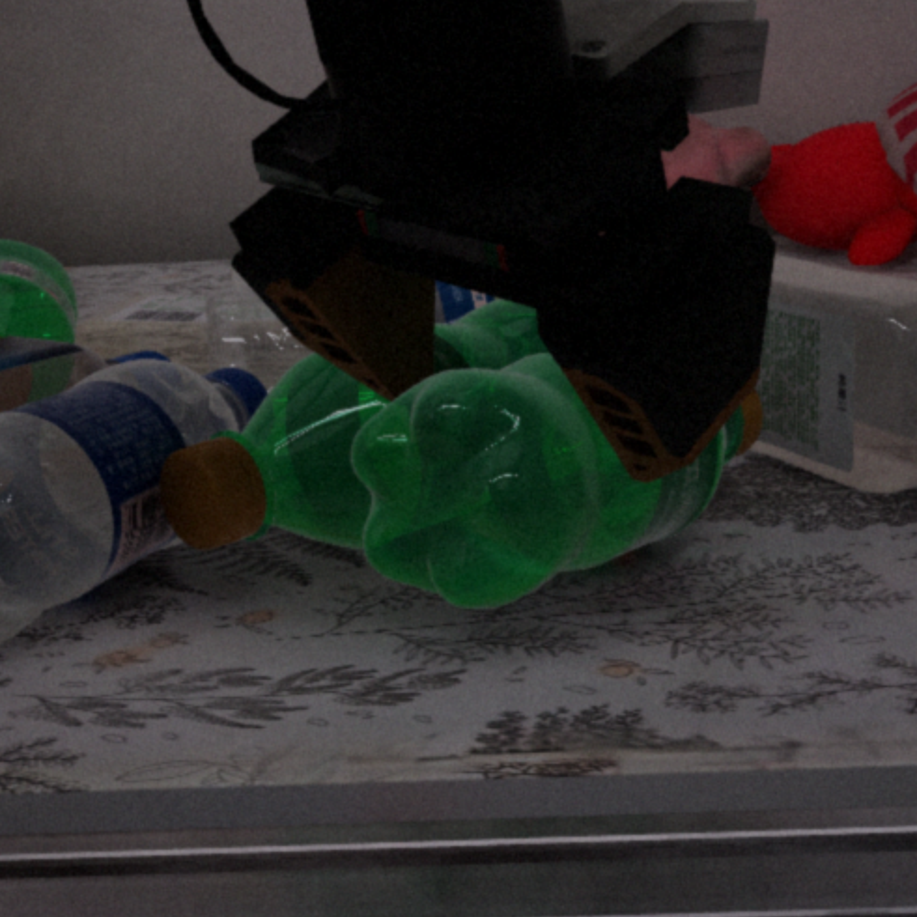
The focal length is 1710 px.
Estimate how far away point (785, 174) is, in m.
0.97
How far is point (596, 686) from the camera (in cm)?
41.8
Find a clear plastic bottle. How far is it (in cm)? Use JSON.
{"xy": [4, 518], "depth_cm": 43.6}
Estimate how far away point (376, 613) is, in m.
0.47
